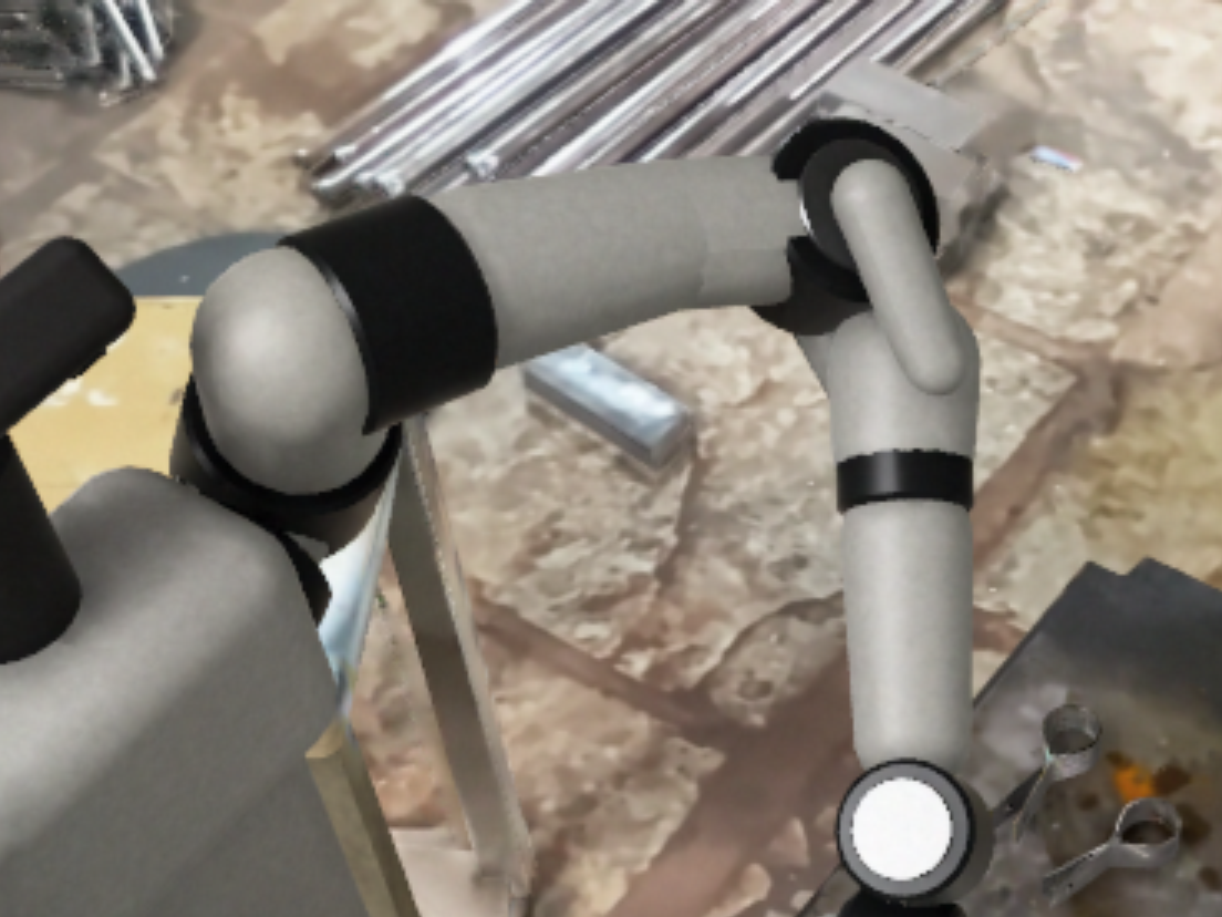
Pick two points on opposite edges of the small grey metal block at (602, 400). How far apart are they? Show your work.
Physical size ≈ 8.1 cm
Edge pixels: (587, 425), (622, 369)
Size in the image = sqrt((622 - 587)^2 + (425 - 369)^2) = 66 px
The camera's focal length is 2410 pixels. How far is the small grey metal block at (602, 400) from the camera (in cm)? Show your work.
Distance = focal length * physical size / size in the image = 2410 * 8.1 / 66 = 295.8 cm
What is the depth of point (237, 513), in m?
1.039
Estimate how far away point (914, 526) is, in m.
1.085
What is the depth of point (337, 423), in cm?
98.0
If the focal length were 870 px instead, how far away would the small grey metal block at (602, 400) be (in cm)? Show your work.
Distance = focal length * physical size / size in the image = 870 * 8.1 / 66 = 106.8 cm
